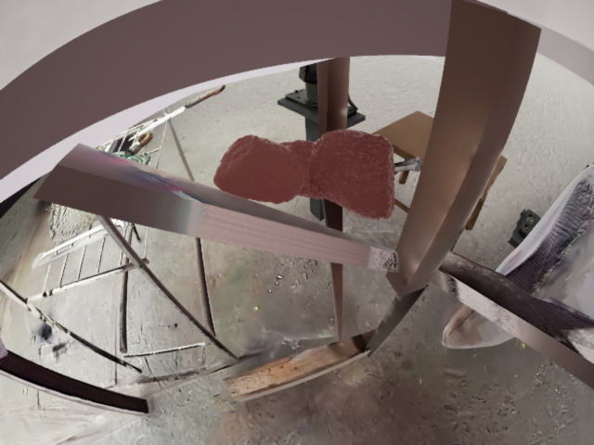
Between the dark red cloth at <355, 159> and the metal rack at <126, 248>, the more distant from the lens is the metal rack.
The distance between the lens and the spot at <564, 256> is 115 mm.
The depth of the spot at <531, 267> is 148 mm.
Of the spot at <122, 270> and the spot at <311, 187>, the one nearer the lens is the spot at <311, 187>.
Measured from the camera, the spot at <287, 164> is 174 mm away.
